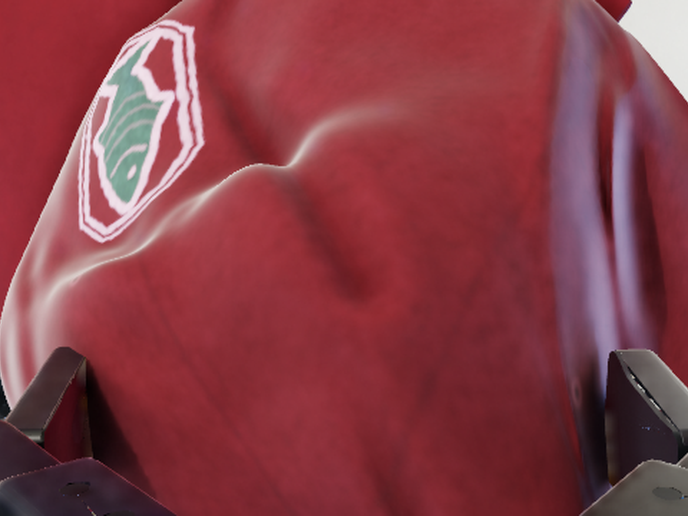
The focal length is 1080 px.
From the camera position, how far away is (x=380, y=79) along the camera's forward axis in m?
0.182

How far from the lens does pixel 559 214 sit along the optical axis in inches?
6.35

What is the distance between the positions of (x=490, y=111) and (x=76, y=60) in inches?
4.80

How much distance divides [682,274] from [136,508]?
150 millimetres

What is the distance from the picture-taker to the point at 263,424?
0.154 metres

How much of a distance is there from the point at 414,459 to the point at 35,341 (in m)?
0.086

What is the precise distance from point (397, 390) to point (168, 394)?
3.7 centimetres

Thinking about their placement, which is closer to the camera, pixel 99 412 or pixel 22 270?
pixel 99 412

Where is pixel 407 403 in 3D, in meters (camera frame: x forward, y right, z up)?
(0.142, 0.008, -0.019)

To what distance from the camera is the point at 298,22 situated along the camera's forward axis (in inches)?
8.05

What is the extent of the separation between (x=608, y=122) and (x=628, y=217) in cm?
2.6

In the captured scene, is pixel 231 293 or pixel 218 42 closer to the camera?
pixel 231 293

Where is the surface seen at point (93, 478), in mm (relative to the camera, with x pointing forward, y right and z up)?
(109, -25, -22)

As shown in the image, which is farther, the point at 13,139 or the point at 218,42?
the point at 13,139

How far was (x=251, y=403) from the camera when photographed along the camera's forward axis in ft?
0.508

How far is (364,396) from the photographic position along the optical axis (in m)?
0.144

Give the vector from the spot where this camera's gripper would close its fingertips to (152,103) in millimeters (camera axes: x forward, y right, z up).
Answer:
(24, -39, 52)

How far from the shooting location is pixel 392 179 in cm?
15.0

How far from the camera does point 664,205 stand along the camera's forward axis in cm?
21.8

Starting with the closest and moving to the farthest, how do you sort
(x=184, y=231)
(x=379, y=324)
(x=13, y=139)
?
(x=379, y=324) → (x=184, y=231) → (x=13, y=139)

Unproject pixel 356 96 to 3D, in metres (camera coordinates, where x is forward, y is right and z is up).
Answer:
(0.179, 0.002, 0.027)

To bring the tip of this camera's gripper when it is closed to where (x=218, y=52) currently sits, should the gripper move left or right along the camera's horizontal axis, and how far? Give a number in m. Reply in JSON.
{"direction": "left", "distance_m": 0.026}

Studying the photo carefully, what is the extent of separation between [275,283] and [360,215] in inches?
0.58

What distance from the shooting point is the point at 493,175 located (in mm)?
157

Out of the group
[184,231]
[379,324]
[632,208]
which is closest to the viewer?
[379,324]

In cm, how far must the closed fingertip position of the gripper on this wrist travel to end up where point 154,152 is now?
5.7

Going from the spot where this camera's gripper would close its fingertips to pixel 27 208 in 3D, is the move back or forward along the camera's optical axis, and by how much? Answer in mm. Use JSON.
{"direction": "forward", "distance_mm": 82}
